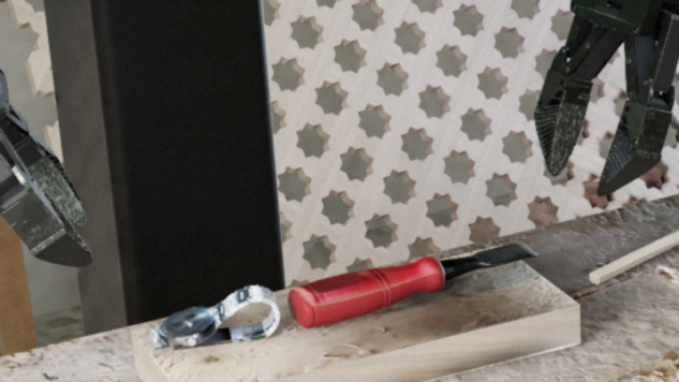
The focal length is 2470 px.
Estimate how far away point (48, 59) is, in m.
3.13
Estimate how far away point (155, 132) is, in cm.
209.8
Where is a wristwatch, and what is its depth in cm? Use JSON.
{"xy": [202, 325], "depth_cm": 173.0}
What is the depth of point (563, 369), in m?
1.75
